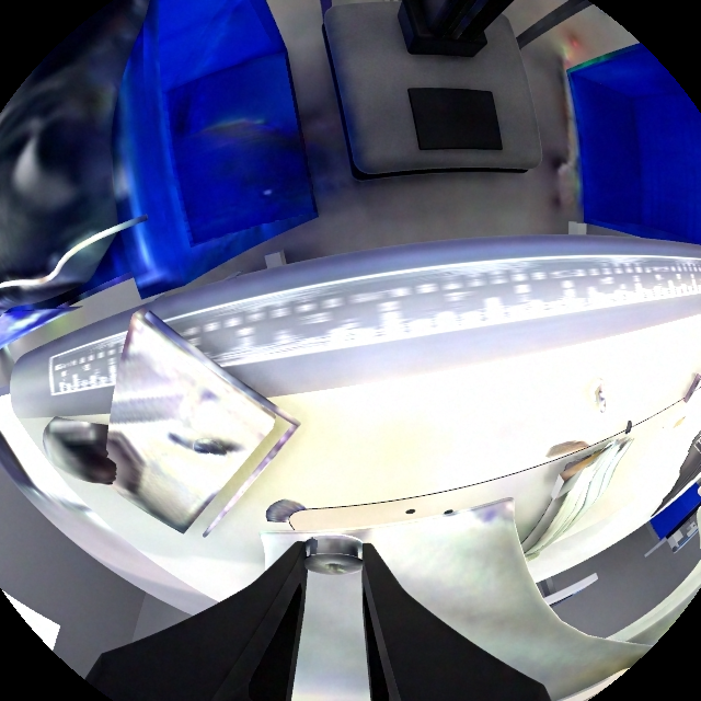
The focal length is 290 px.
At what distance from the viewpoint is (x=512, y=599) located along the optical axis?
0.310 feet

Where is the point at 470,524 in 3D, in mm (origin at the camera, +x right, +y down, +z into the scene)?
(72, 104, 143)

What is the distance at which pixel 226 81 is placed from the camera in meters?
0.51

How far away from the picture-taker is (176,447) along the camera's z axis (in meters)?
0.11

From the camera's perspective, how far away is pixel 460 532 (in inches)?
5.55

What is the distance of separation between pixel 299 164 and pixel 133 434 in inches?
30.26

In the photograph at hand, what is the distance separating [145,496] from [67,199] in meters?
0.17

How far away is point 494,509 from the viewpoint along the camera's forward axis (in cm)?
14.5

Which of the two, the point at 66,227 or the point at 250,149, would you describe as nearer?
the point at 66,227

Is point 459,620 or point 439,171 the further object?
point 439,171

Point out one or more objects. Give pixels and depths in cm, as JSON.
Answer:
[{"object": "flat rectangular slab", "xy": [180, 379], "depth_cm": 9.0}]

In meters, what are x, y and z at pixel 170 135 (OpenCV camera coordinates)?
(-0.509, -0.608, 0.553)

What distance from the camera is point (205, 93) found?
0.52 m

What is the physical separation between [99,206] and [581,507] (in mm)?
340

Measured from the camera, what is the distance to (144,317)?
0.08 metres

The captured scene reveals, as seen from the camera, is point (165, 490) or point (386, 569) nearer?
point (386, 569)

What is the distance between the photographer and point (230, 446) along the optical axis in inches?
4.16

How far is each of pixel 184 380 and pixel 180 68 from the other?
88.0 centimetres
